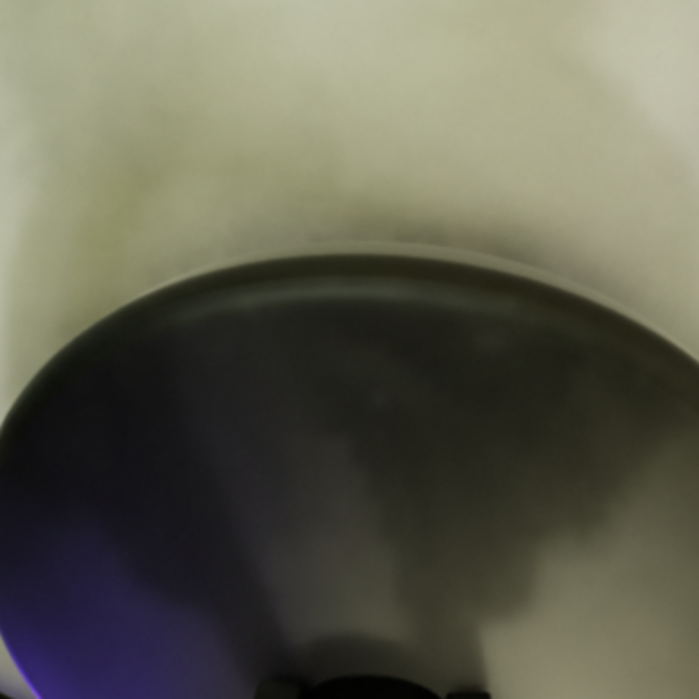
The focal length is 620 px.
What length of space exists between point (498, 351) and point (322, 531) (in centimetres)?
3.5

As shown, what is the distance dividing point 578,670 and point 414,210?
83 mm

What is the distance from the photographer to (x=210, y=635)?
0.09m

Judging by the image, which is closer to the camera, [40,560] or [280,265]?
[280,265]

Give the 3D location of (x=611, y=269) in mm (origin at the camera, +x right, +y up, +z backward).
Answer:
(47, 14, -104)

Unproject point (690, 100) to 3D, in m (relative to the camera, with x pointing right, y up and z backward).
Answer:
(0.060, 0.044, -0.092)

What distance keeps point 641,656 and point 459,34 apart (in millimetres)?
109

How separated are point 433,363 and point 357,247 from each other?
0.059 feet

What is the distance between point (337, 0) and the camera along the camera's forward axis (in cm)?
9.6

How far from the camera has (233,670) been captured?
3.79 inches

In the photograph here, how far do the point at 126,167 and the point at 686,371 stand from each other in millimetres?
102

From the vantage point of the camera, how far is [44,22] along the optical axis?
0.10 m

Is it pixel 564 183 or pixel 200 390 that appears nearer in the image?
pixel 200 390

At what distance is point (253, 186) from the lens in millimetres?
108

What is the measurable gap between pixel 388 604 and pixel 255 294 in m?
0.05

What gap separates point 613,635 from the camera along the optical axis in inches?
3.30

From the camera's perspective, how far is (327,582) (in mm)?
86

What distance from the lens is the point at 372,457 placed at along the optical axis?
78 millimetres

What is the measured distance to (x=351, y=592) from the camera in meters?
0.09

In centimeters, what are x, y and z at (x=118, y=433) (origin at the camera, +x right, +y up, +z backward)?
(-3.3, -1.2, -8.3)
